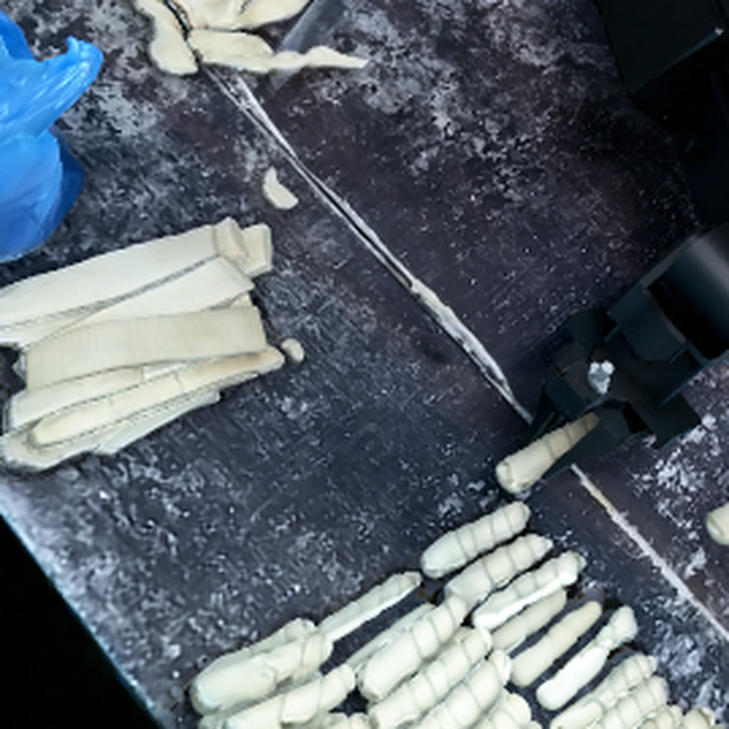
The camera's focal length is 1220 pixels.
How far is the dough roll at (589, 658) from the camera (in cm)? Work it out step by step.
True size ≈ 8.9 cm
Edges: (542, 705), (634, 616)
Size in pixels = √((634 - 542)² + (705 - 616)²) = 128 px
Distance = focal length · true size / size in pixels = 1220 · 8.9 / 128 = 84.8 cm
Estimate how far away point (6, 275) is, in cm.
91.4
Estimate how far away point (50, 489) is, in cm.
84.6
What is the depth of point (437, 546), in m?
0.849
